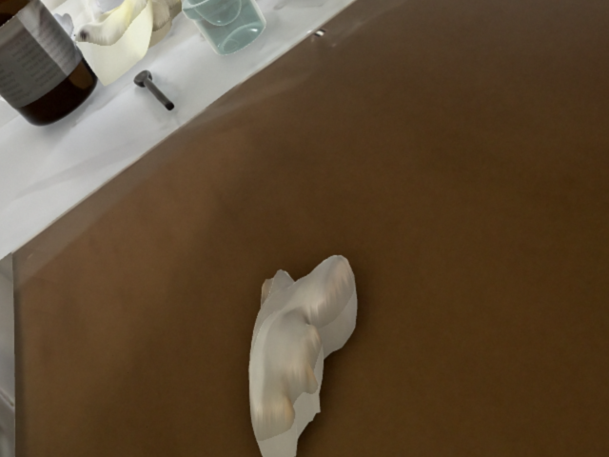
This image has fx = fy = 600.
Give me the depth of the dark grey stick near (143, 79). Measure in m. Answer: 0.333 m.
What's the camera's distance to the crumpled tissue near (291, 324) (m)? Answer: 0.143 m.
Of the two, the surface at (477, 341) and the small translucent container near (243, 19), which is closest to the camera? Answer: The surface at (477, 341).
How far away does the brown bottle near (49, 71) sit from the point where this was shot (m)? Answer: 0.345 m.
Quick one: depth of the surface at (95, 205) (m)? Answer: 0.267 m.
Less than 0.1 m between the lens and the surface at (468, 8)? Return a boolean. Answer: False
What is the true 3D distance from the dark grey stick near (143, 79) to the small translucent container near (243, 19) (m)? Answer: 0.072 m.
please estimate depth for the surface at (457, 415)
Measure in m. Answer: 0.122 m.
